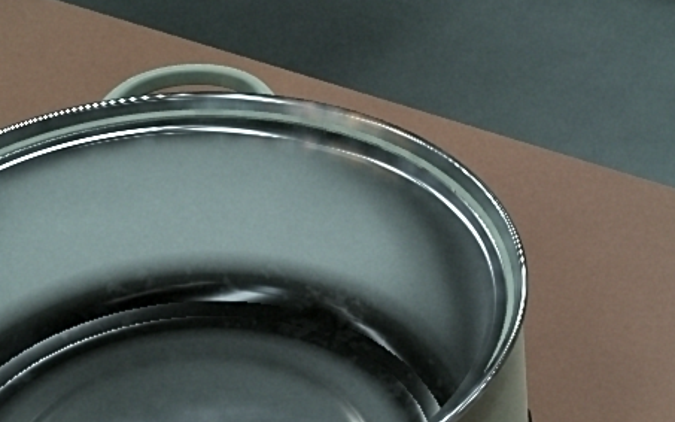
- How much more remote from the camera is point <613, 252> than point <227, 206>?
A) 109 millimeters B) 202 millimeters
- A) 109 millimeters
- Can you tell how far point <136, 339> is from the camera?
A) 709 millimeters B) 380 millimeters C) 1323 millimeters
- A) 709 millimeters
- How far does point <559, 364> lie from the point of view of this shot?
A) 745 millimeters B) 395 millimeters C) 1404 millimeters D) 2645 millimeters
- A) 745 millimeters
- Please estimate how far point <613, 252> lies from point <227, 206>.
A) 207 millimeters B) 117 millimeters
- A) 207 millimeters
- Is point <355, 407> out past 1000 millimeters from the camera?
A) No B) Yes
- A) No
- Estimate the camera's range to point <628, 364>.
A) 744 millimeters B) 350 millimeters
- A) 744 millimeters
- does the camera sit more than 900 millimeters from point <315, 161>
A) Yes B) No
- B) No
